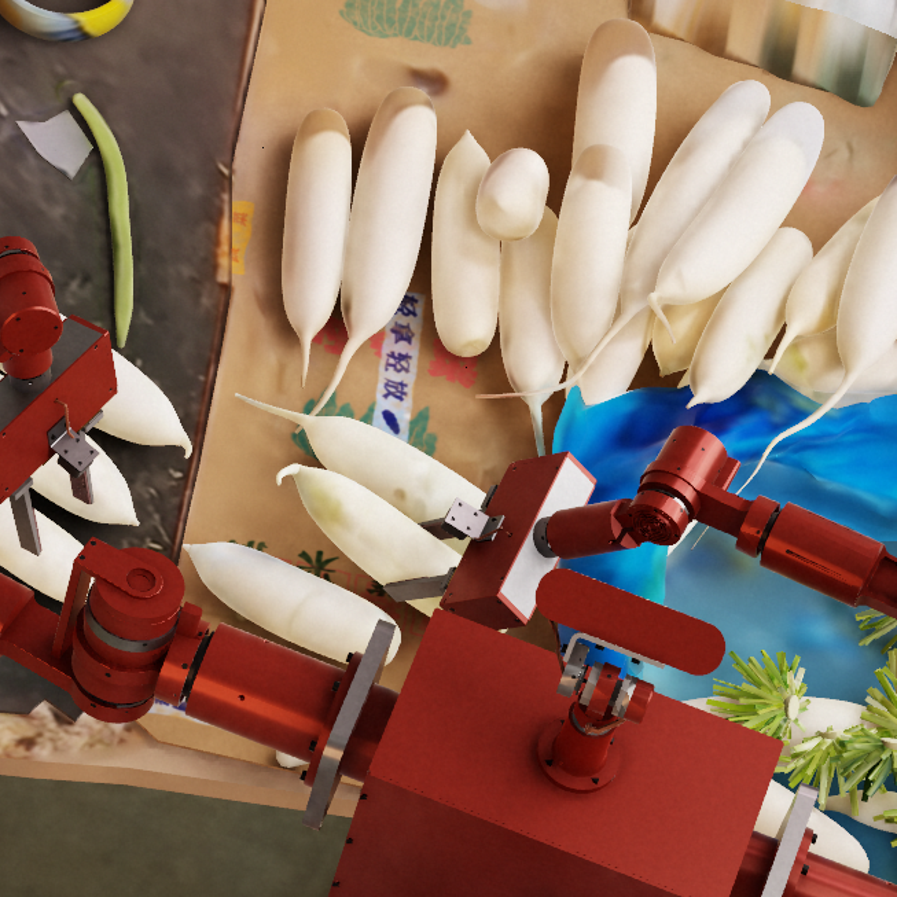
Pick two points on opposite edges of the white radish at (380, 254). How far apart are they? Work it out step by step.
Actual span ≈ 6.6 cm
Opposite edges: (346, 248), (416, 262)
Apparent span = √((416 - 346)² + (262 - 248)²) = 71 px
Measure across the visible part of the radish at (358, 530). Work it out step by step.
Actual span ≈ 5.9 cm
Opposite edges: (343, 553), (382, 498)
Apparent span = √((382 - 343)² + (553 - 498)²) = 67 px
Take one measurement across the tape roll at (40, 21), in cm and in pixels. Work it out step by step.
Actual span ≈ 10.8 cm
Opposite edges: (8, 21), (120, 21)
Apparent span = 120 - 8 = 112 px
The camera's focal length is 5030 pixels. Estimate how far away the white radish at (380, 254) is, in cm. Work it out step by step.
Depth = focal length × actual span / apparent span = 5030 × 6.6 / 71 = 467.6 cm
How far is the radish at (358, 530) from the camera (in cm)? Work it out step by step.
Depth = focal length × actual span / apparent span = 5030 × 5.9 / 67 = 442.9 cm
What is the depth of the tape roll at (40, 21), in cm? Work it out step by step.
Depth = focal length × actual span / apparent span = 5030 × 10.8 / 112 = 485.0 cm
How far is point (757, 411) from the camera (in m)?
4.57
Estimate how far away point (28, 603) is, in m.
4.21
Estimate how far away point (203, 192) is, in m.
4.74
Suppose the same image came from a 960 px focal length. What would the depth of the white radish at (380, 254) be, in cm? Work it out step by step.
Depth = focal length × actual span / apparent span = 960 × 6.6 / 71 = 89.2 cm
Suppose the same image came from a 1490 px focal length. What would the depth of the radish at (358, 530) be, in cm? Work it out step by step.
Depth = focal length × actual span / apparent span = 1490 × 5.9 / 67 = 131.2 cm
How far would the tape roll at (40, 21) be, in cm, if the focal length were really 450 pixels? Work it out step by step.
Depth = focal length × actual span / apparent span = 450 × 10.8 / 112 = 43.4 cm
